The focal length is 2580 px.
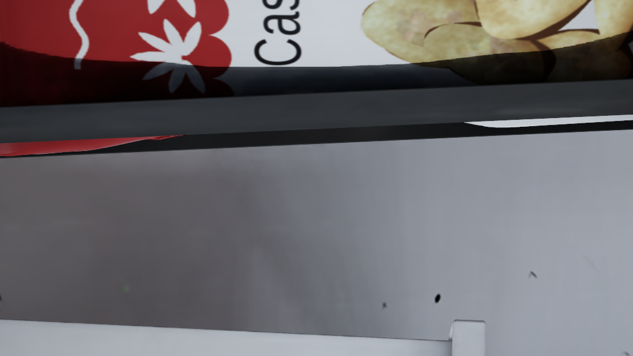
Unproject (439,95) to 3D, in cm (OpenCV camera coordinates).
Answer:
(4.3, -2.8, 89.6)

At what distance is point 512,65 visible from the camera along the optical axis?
2.972ft

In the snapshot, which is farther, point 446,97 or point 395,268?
point 395,268

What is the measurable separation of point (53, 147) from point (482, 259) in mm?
380

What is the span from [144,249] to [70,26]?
1.226 ft

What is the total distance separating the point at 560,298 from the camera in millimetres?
1255

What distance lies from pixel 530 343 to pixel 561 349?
15 mm

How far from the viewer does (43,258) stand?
125.7cm

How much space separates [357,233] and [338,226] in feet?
0.033

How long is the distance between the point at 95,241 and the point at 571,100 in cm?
40.8

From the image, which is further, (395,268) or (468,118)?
(395,268)

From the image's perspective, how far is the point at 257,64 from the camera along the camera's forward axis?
897 millimetres

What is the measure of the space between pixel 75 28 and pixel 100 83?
0.079ft

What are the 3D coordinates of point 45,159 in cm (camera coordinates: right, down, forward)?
(-13.4, -0.9, 127.2)

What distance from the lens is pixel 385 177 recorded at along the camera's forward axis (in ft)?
4.172

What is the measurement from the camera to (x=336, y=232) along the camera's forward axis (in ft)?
4.144

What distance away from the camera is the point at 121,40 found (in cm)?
89.5

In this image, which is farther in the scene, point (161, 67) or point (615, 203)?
point (615, 203)

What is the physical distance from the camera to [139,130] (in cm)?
91.5

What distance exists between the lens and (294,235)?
1.262 m

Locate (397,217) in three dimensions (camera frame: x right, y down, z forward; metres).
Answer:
(0.040, 0.019, 1.266)
